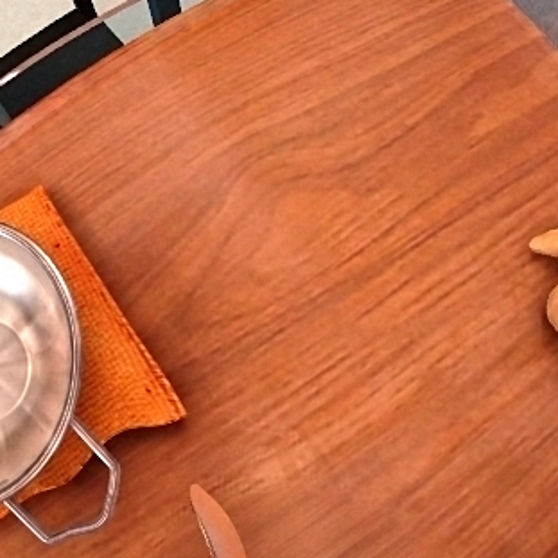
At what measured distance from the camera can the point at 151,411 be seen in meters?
0.181

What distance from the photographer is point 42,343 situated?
0.601 ft

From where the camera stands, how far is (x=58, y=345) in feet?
0.588

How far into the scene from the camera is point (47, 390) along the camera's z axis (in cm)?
17.8

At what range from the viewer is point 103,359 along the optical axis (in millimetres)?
185

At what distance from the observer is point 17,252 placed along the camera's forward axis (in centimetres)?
17.3

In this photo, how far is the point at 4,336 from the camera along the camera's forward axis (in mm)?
186

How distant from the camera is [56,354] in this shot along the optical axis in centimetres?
17.9
